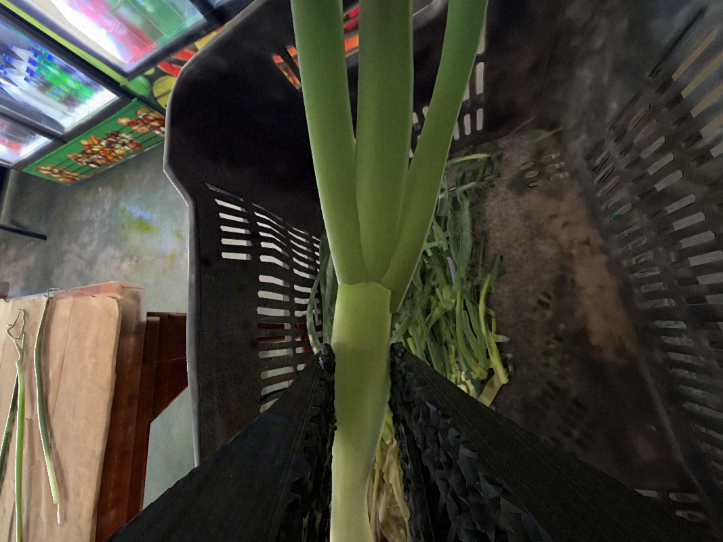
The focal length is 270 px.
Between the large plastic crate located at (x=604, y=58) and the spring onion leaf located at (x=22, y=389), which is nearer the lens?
The large plastic crate is the nearer one.
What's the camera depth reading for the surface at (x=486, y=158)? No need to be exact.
Approximately 42 centimeters.
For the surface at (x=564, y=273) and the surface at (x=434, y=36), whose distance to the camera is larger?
I'd go with the surface at (x=564, y=273).
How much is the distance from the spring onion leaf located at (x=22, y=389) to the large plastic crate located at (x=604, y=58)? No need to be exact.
Around 93 centimeters.
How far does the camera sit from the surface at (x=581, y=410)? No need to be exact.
Looks like 34 centimeters.
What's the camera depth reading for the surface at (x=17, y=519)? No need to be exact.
Looks like 37 centimeters.
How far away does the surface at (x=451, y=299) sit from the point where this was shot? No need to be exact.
It's roughly 39 centimeters from the lens.
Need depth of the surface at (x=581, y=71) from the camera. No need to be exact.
That's 31 centimeters.
